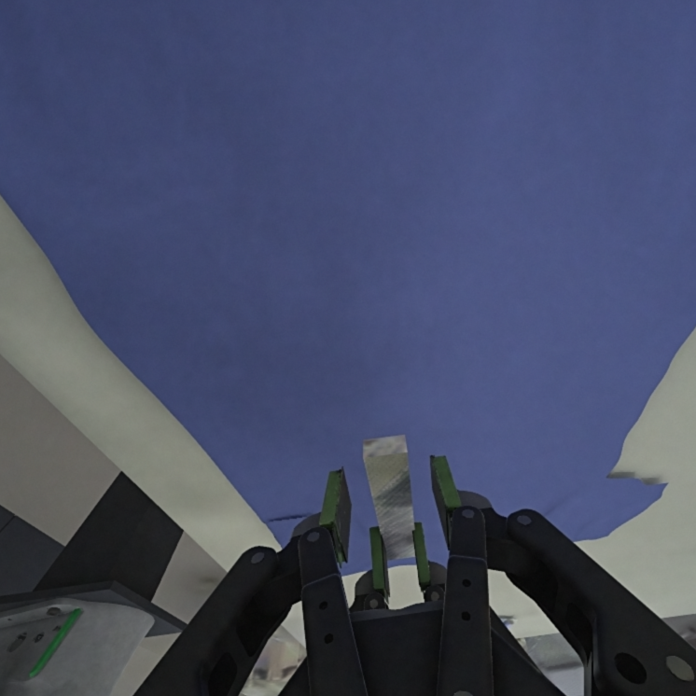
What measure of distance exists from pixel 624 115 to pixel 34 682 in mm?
822

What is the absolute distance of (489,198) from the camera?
0.197 m

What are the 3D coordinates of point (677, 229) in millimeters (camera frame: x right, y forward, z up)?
(229, 196, 78)

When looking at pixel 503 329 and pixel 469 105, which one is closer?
pixel 469 105

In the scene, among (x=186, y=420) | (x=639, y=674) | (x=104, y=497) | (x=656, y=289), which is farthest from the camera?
(x=104, y=497)

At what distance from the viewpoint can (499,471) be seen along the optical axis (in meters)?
0.320

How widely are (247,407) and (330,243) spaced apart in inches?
6.24

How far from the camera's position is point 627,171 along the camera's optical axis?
18.3 cm

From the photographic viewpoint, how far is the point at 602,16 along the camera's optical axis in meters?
0.159

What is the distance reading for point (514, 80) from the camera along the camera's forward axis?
17.5cm

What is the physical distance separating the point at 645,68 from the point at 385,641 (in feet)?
0.913

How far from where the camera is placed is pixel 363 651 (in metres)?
0.068

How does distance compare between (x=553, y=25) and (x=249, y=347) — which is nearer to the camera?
(x=553, y=25)

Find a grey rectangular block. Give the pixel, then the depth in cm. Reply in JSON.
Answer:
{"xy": [385, 493], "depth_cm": 15.9}

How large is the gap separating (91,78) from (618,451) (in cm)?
49.6

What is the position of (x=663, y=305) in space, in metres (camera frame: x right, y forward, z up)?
(0.251, 0.216, 0.030)

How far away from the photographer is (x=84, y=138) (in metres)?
0.205

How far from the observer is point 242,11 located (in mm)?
175
